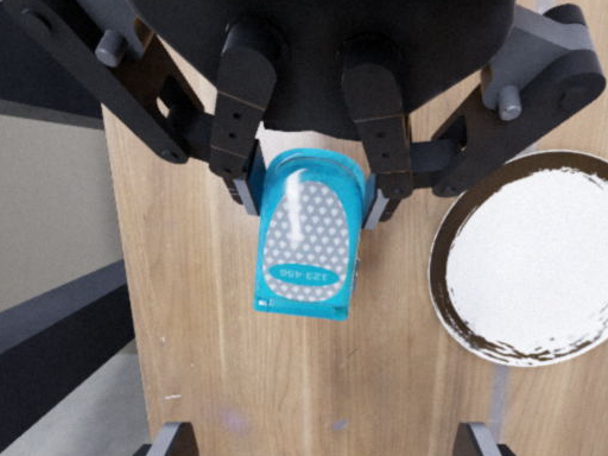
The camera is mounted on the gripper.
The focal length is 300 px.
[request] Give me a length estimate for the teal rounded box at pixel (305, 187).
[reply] around 0.086 m
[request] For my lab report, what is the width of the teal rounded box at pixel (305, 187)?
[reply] It measures about 0.050 m.
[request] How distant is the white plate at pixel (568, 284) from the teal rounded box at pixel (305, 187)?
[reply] I get 0.384 m.
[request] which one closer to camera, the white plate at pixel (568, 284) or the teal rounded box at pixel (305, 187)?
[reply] That would be the teal rounded box.
